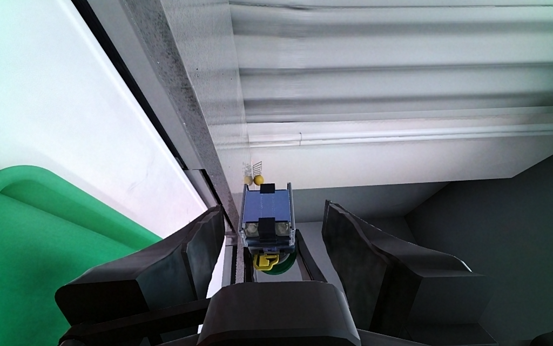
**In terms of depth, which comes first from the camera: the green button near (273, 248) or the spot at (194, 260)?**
the spot at (194, 260)

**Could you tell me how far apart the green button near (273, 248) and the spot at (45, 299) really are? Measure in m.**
around 0.218 m

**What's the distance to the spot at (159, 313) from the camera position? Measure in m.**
around 0.043 m

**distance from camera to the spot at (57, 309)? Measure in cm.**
around 17.4 cm

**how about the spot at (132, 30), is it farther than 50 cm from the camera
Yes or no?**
no

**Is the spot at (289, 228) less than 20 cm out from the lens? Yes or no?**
yes

